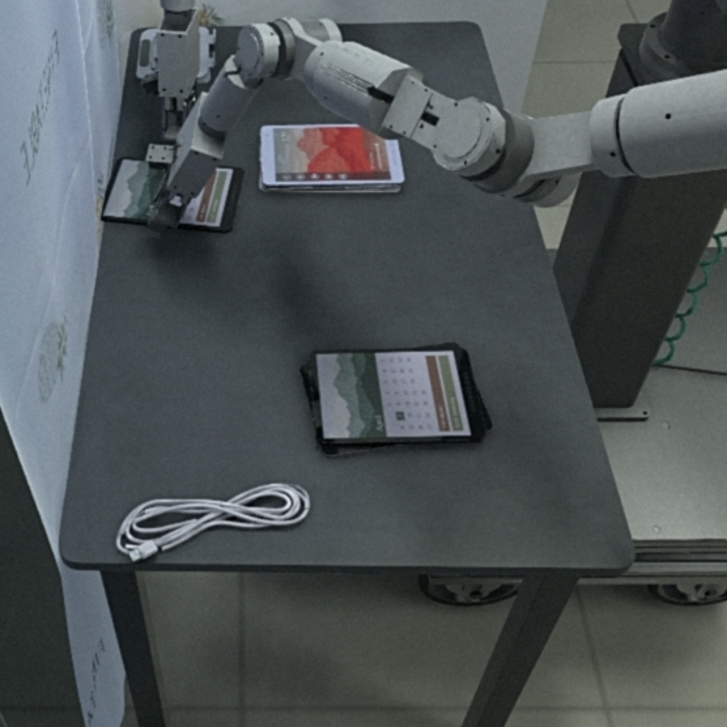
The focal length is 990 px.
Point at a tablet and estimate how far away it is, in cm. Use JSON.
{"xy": [343, 382], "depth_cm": 117.3}
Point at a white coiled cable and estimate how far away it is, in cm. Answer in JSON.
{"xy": [151, 547], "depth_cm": 103.2}
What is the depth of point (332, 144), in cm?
146.2
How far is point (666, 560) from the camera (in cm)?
147.5
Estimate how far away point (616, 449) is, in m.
1.492
